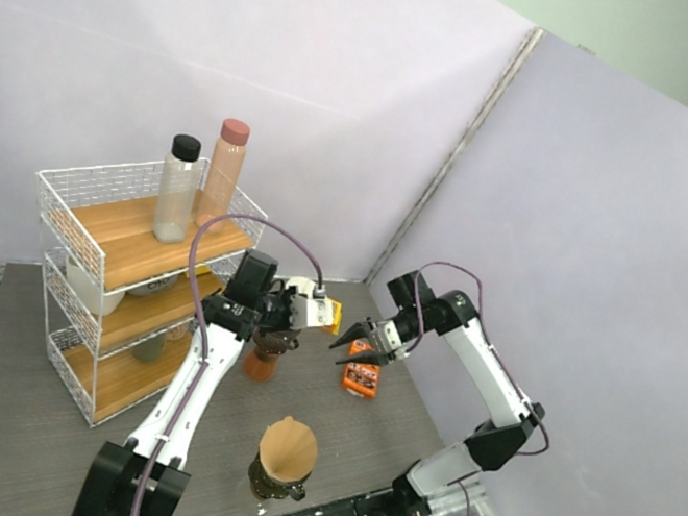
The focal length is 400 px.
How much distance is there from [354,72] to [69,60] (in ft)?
1.961

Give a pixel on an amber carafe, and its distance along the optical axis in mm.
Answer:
(255, 360), 1000 mm

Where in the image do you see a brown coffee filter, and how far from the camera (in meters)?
(293,432), 0.743 meters

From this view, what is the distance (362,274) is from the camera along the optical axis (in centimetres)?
158.0

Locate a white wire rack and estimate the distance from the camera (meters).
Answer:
[81, 227], 0.542 meters

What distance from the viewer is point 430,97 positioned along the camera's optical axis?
1108 mm

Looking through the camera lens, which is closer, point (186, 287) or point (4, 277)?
point (186, 287)

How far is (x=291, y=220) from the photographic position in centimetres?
124.7

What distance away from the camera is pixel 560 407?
950 mm

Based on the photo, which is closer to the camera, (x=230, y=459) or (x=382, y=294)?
(x=230, y=459)

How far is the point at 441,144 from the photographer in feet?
4.075

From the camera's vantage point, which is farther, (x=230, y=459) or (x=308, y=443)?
(x=230, y=459)

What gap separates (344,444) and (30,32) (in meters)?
1.088

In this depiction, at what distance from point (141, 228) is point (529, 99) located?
0.992 m

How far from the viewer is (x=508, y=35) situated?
1.061 metres

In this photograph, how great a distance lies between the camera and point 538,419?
0.670 meters

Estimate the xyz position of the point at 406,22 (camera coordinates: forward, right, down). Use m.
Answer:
(0.942, 0.140, -0.536)

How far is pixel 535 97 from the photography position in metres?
1.067

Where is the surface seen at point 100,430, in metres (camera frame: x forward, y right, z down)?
(0.793, -0.502, 0.355)

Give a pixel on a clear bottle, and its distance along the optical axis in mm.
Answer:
(172, 222), 658 mm

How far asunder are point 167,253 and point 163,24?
457 mm
